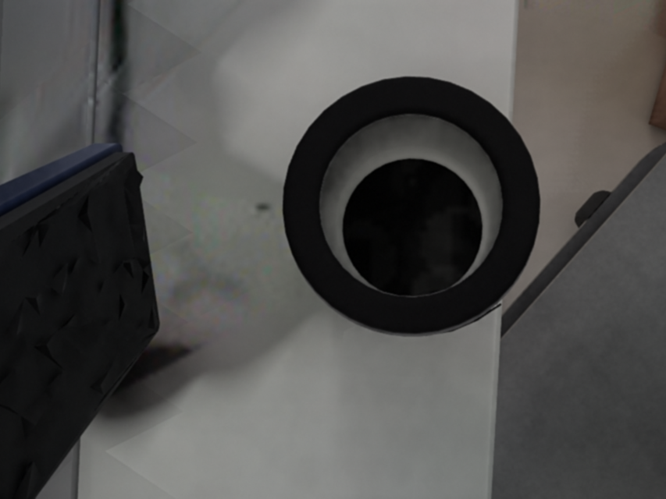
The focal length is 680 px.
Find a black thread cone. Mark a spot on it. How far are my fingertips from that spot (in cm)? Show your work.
Where the fingertips would meet: pixel (417, 243), depth: about 9.0 cm
Black thread cone: pixel (319, 204), depth: about 7.5 cm
Ahead = object depth - fingertip depth = 7.5 - 9.0 = -1.5 cm
Right of the fingertips: about -1.1 cm
Down from the fingertips: about -0.4 cm
Straight-line distance = sqrt(ahead^2 + right^2 + down^2) = sqrt((-1.5)^2 + (-1.1)^2 + (-0.4)^2) = 1.9 cm
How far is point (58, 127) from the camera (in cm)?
18.8
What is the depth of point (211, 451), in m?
0.190
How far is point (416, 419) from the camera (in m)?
0.188
